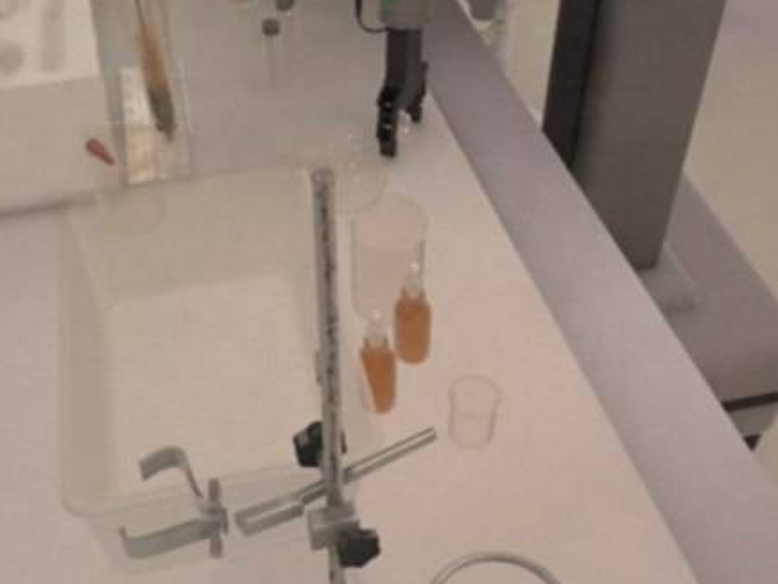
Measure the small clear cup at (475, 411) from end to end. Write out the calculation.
Actual size ≈ 6.1 cm
Endpoints: (475, 376), (475, 449)
Size in pixels = 449 - 376 = 73 px
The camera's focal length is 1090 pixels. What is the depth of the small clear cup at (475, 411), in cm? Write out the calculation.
Distance = focal length · actual size / size in pixels = 1090 · 6.1 / 73 = 91.1 cm
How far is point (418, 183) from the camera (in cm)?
117.9
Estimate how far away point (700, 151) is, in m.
2.445
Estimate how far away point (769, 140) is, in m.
2.470
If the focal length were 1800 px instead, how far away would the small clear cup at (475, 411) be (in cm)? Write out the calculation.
Distance = focal length · actual size / size in pixels = 1800 · 6.1 / 73 = 150.4 cm
